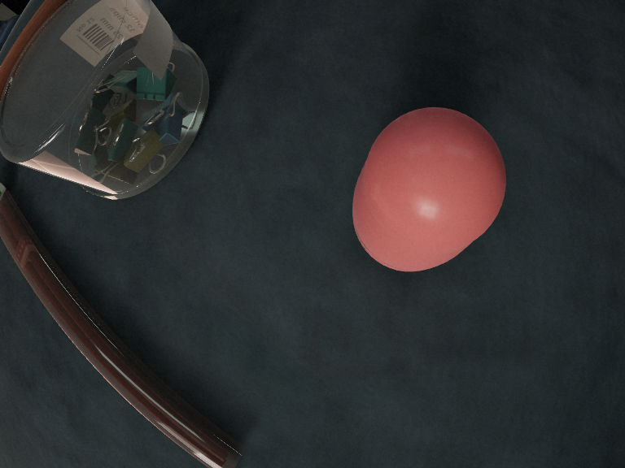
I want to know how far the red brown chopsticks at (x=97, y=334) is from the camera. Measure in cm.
13.5 cm

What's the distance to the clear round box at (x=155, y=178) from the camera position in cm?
14.3 cm

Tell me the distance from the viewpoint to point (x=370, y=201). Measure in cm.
6.6 cm

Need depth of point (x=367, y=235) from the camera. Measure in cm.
8.4 cm

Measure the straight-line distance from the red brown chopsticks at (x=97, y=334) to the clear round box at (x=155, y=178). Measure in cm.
8.6 cm

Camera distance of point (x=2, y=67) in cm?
17.4 cm

